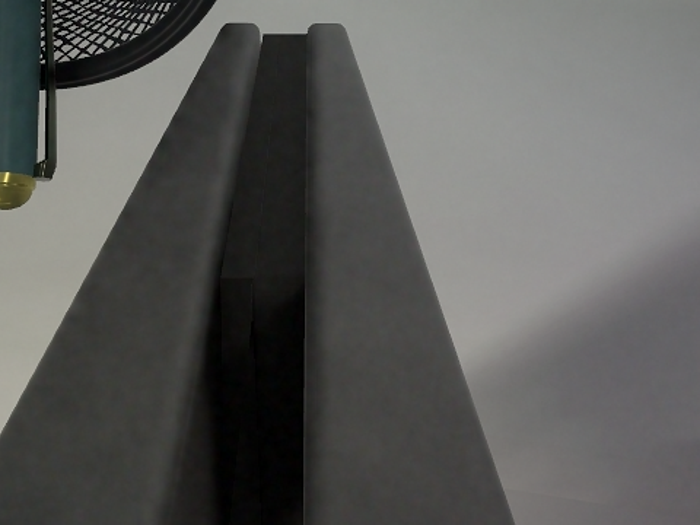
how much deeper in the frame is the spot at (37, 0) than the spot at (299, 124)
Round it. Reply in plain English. Roughly 8 cm farther from the camera.
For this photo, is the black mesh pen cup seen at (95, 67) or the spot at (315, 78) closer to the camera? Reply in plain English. The spot at (315, 78) is the nearer one.
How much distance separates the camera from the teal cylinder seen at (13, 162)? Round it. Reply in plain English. Maybe 14 cm.
